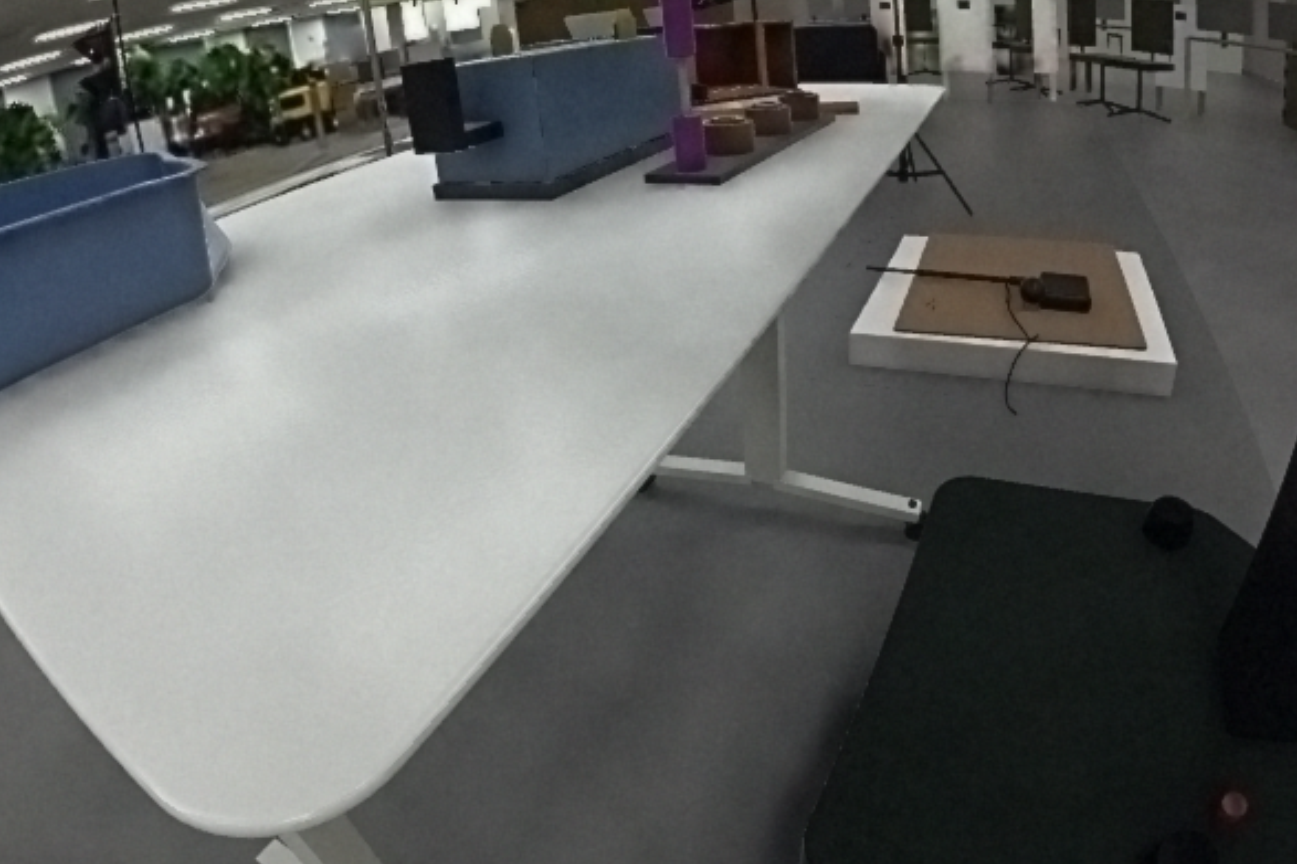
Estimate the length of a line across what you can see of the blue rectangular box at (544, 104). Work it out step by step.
Actual size ≈ 9.3 cm
Edges: (536, 48), (555, 178)
Apparent size = √((555 − 536)² + (178 − 48)²) = 131 px
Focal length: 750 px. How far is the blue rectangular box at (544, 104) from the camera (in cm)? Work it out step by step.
Depth = focal length × actual size / apparent size = 750 × 9.3 / 131 = 53.2 cm
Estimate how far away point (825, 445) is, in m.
1.596
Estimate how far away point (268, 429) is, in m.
0.251
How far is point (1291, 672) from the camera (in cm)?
42.2
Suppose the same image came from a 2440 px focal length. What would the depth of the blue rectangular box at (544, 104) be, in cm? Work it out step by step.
Depth = focal length × actual size / apparent size = 2440 × 9.3 / 131 = 173.2 cm
